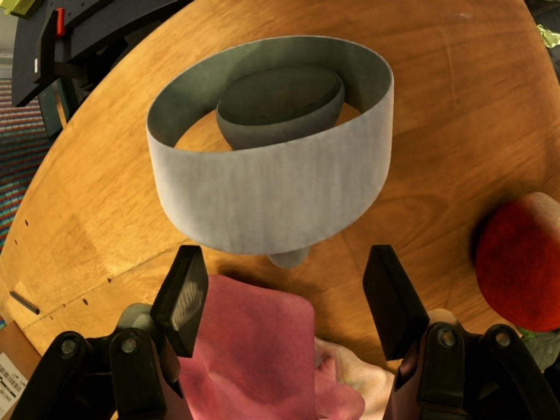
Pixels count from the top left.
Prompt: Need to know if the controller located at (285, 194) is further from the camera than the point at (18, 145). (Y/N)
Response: N.

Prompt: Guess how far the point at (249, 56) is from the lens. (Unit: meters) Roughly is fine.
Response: 0.10 m.

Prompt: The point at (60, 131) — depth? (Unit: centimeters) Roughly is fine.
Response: 102 cm.

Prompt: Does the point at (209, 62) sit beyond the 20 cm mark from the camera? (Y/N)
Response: N.

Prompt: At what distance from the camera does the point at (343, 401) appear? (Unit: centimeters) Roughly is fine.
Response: 14 cm.

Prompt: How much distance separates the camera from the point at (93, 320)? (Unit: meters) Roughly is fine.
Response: 0.23 m.

